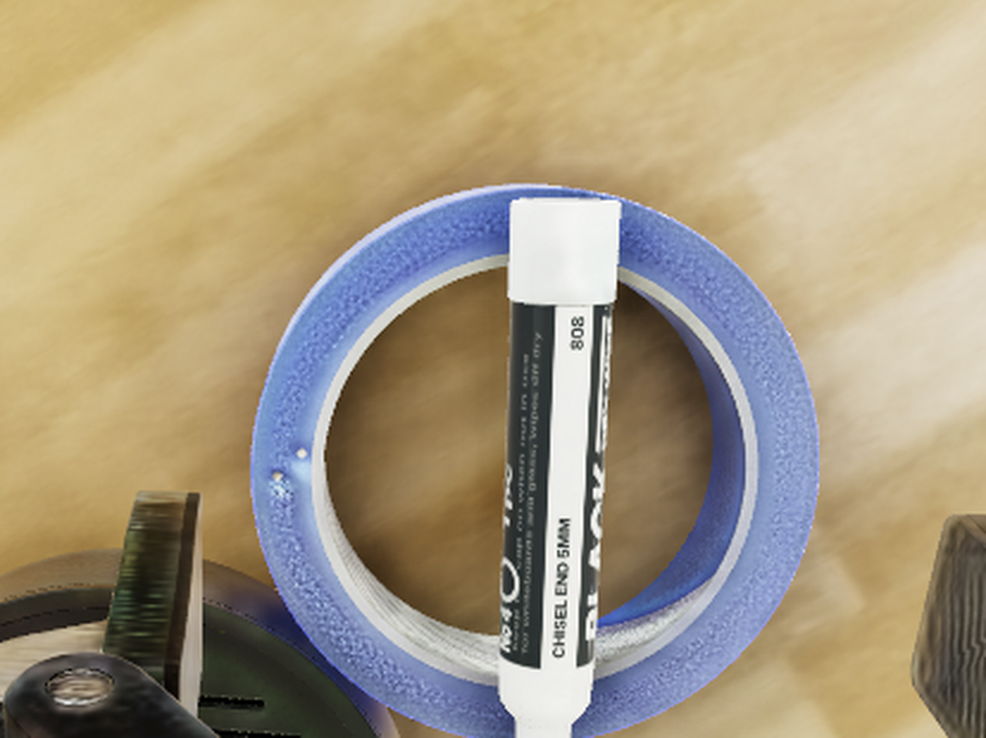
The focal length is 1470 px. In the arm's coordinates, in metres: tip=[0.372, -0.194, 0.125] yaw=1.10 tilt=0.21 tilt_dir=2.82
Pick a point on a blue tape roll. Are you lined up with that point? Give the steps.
Blue tape roll: at (301, 543)
Spot straight below the gripper: (460, 381)
Error right in the image ≈ -0.030 m
Error up in the image ≈ -0.027 m
Image right, in the arm's axes = (cos(yaw), sin(yaw)) = (cos(1.10), sin(1.10)) = (0.454, 0.891)
Image up, in the arm's axes = (-sin(yaw), cos(yaw)) = (-0.891, 0.454)
Move = error right × image right + error up × image up = -0.030 × (0.454, 0.891) + (-0.027) × (-0.891, 0.454) = (0.010, -0.039) m
Goal = tip + move = (0.372, -0.194) + (0.010, -0.039) = (0.382, -0.233) m
Distance to move = √(0.010² + (-0.039)²) = 0.040 m
Lined up (within 0.02 m)? 0.040 ≥ 0.02, so no
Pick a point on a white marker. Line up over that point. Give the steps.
White marker: at (565, 379)
Spot straight below the gripper: (460, 381)
Error right in the image ≈ 0.014 m
Error up in the image ≈ 0.007 m
Image right, in the arm's axes = (cos(yaw), sin(yaw)) = (cos(1.10), sin(1.10)) = (0.454, 0.891)
Image up, in the arm's axes = (-sin(yaw), cos(yaw)) = (-0.891, 0.454)
Move = error right × image right + error up × image up = 0.014 × (0.454, 0.891) + 0.007 × (-0.891, 0.454) = (0.000, 0.016) m
Goal = tip + move = (0.372, -0.194) + (0.000, 0.016) = (0.372, -0.178) m
Distance to move = √(0.000² + 0.016²) = 0.016 m
Already lined up (within 0.02 m)? 0.016 < 0.02, so yes
